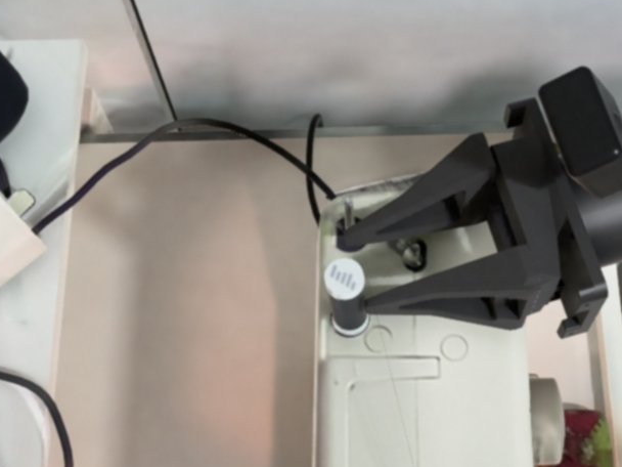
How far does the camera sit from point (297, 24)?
0.829 meters

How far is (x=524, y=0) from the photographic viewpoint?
0.793 m

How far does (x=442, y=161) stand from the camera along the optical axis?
509 mm

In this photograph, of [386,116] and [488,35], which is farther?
[386,116]

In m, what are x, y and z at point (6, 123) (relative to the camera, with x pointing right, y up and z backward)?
(-0.217, 0.079, -0.810)

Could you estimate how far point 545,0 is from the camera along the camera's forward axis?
2.597 ft

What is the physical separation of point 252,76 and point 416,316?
0.398 m

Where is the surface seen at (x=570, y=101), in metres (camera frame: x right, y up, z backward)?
(0.101, 0.051, -0.428)

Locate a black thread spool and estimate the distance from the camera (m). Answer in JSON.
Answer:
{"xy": [345, 299], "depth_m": 0.504}

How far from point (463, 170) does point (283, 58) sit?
397 millimetres

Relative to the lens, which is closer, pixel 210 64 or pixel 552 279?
pixel 552 279

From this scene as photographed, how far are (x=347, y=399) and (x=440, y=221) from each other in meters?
0.098

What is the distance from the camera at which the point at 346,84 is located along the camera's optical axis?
2.975ft

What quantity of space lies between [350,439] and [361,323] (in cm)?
5.6

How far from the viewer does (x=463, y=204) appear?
0.530 m

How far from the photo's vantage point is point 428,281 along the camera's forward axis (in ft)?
1.631

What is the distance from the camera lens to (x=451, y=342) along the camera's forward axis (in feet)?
1.792

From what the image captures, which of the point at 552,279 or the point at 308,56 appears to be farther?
the point at 308,56
